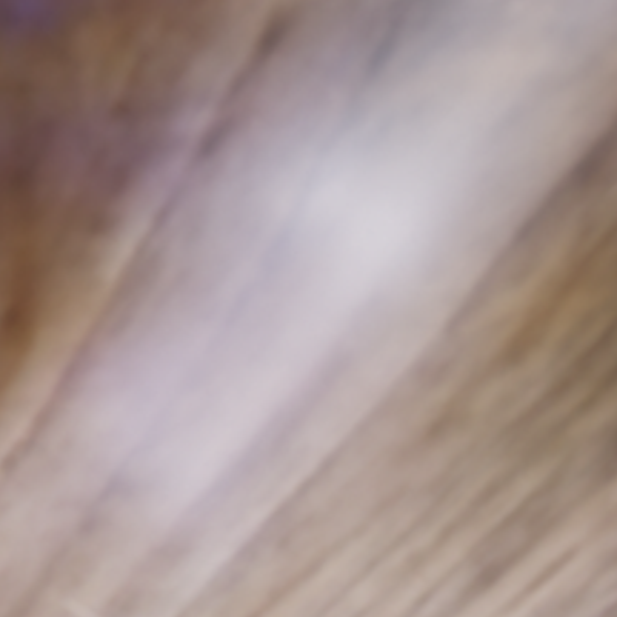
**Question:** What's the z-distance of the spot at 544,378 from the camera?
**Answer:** Its depth is about 15.0 centimeters.

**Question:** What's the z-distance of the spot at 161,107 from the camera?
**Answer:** Its depth is about 14.5 centimeters.

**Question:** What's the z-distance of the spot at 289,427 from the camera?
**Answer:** Its depth is about 15.7 centimeters.

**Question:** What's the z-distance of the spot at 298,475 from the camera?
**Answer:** Its depth is about 15.9 centimeters.

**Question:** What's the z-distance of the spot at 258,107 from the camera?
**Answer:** Its depth is about 14.4 centimeters.

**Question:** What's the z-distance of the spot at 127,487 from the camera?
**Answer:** Its depth is about 16.3 centimeters.

